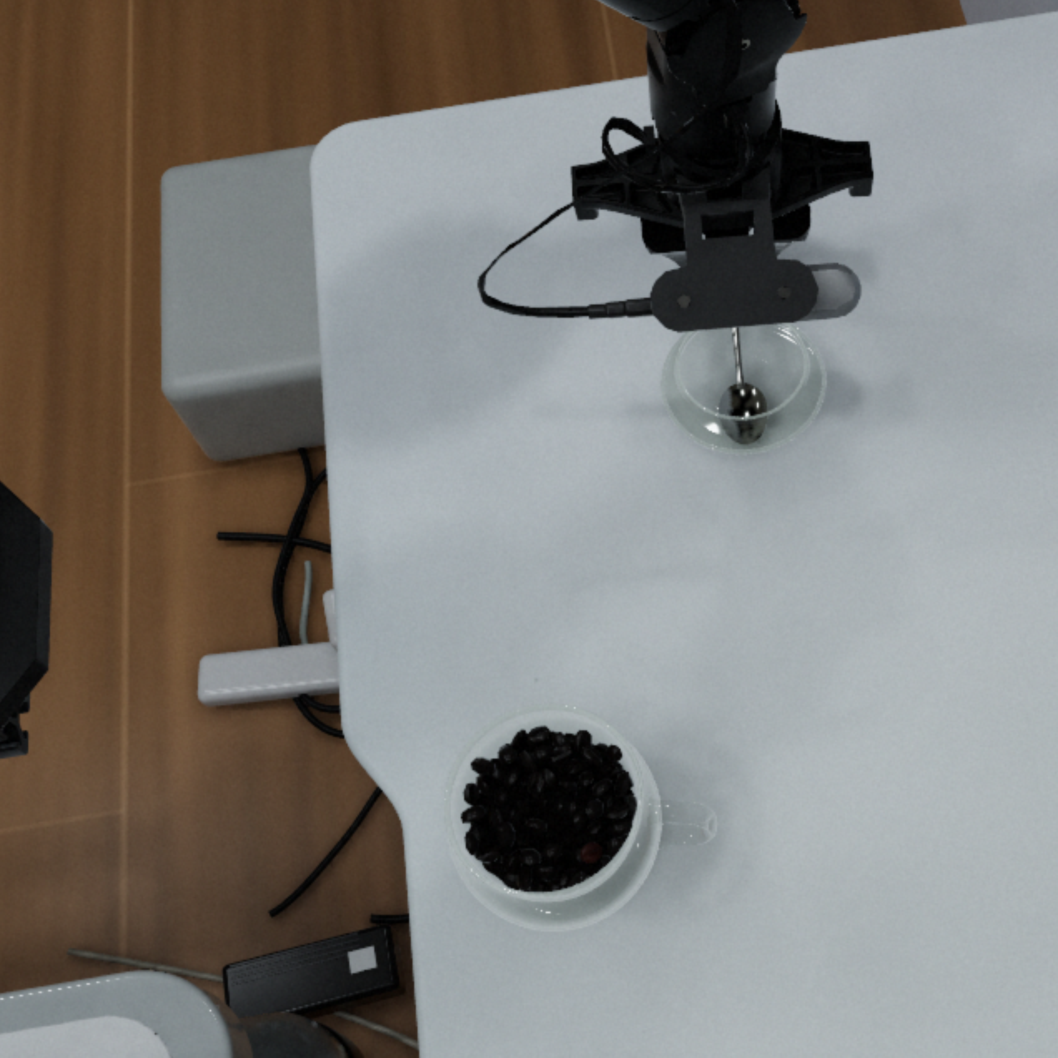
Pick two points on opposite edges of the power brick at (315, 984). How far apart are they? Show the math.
Physical span ~ 6.6 cm
Edge pixels: (305, 944), (323, 1016)
Span in pixels = sqrt((323 - 305)**2 + (1016 - 944)**2) = 74 px
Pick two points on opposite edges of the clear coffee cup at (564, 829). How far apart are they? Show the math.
Physical span ~ 10.0 cm
Edge pixels: (465, 745), (636, 890)
Span in pixels = sqrt((636 - 465)**2 + (890 - 745)**2) = 224 px
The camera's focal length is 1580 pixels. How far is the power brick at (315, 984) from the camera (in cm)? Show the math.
Depth = focal length * physical span / span in pixels = 1580 * 6.6 / 74 = 140.9 cm
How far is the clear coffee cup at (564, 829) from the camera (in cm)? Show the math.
Depth = focal length * physical span / span in pixels = 1580 * 10.0 / 224 = 70.5 cm
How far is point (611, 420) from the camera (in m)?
0.86
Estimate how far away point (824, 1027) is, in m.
0.72
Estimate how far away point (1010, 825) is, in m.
0.75
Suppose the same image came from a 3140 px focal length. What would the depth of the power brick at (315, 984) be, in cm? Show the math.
Depth = focal length * physical span / span in pixels = 3140 * 6.6 / 74 = 280.1 cm
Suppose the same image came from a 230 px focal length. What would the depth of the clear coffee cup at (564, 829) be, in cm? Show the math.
Depth = focal length * physical span / span in pixels = 230 * 10.0 / 224 = 10.3 cm
